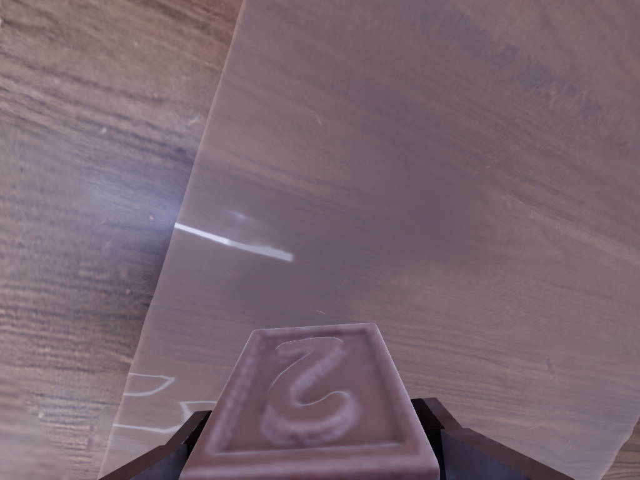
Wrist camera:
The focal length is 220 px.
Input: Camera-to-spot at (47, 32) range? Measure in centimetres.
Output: 10.1 cm
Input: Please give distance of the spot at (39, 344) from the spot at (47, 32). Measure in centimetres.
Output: 15.8 cm
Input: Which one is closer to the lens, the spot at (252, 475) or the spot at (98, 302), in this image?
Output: the spot at (252, 475)
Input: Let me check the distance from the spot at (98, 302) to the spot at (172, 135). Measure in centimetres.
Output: 10.3 cm
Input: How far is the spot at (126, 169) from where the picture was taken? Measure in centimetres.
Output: 11.6 cm
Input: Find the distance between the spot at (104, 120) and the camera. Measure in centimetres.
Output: 11.1 cm
